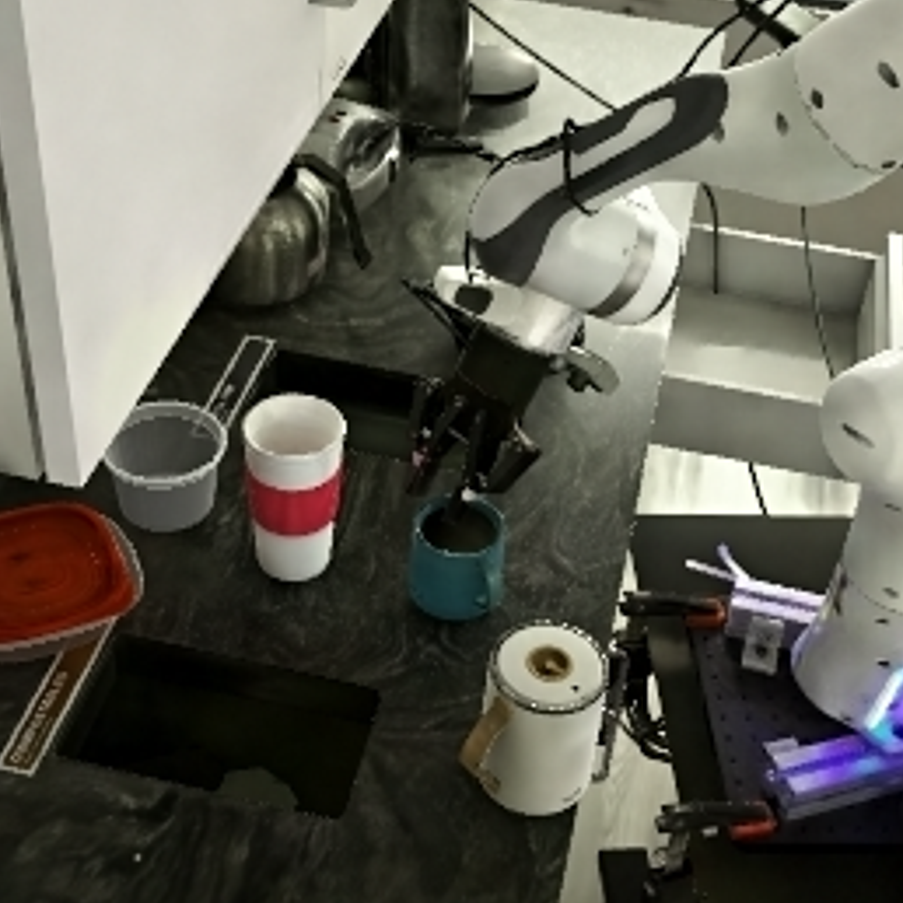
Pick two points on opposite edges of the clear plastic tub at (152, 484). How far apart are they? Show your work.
Real span ≈ 12.8 cm
Edges: (147, 528), (174, 402)
Span in pixels = √((174 − 147)² + (528 − 402)²) = 129 px
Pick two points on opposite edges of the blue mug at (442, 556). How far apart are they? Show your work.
Real span ≈ 8.4 cm
Edges: (409, 556), (504, 556)
Span in pixels = 504 − 409 = 95 px
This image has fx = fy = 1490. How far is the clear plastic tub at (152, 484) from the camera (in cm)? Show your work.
Distance = focal length × real span / span in pixels = 1490 × 12.8 / 129 = 147.8 cm
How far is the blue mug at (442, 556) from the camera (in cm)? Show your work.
Distance = focal length × real span / span in pixels = 1490 × 8.4 / 95 = 131.7 cm
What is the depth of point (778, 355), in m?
2.004
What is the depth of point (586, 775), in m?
1.193
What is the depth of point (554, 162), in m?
1.114
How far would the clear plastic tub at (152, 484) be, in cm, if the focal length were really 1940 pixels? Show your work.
Distance = focal length × real span / span in pixels = 1940 × 12.8 / 129 = 192.5 cm
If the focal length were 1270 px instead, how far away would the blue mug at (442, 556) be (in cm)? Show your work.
Distance = focal length × real span / span in pixels = 1270 × 8.4 / 95 = 112.3 cm
